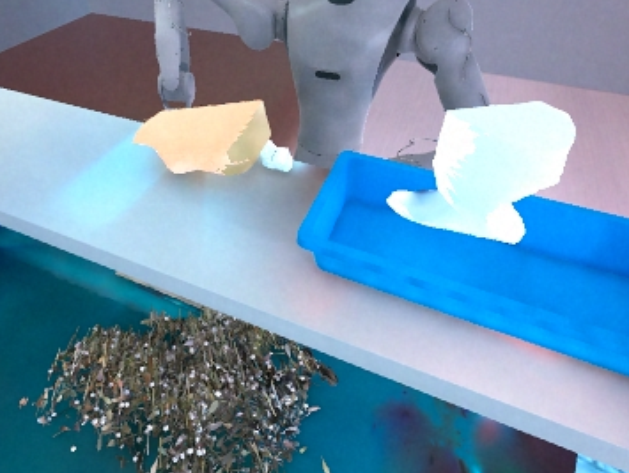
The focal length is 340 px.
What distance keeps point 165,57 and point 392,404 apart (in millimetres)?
1127

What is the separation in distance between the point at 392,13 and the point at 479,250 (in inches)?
26.58

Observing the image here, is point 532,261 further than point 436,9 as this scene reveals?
No

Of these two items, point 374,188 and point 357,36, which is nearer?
point 374,188

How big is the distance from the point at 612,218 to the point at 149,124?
0.714m

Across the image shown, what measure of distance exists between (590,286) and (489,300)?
8.72 inches

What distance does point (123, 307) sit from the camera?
88.1 centimetres

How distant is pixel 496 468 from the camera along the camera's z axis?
766 millimetres

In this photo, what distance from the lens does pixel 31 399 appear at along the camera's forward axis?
2.096 ft

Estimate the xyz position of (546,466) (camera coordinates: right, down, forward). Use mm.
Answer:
(500, 524, 792)

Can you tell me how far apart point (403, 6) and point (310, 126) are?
14.22 inches

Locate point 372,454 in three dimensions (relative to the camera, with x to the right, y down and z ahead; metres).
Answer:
(0.127, 0.500, 0.728)

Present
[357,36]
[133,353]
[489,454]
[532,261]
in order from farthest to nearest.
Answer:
[357,36] → [489,454] → [133,353] → [532,261]

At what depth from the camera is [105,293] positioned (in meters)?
0.905

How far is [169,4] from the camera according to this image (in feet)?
3.238

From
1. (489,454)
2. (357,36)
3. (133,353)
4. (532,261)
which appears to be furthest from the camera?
(357,36)

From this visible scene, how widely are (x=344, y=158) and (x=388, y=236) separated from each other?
0.457ft

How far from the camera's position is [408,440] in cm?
77.0

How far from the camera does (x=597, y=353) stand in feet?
1.404

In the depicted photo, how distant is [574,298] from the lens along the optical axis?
0.518 meters

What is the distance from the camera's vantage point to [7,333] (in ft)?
2.450

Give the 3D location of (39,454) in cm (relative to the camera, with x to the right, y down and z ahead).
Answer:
(-62.0, 48.7, 56.1)
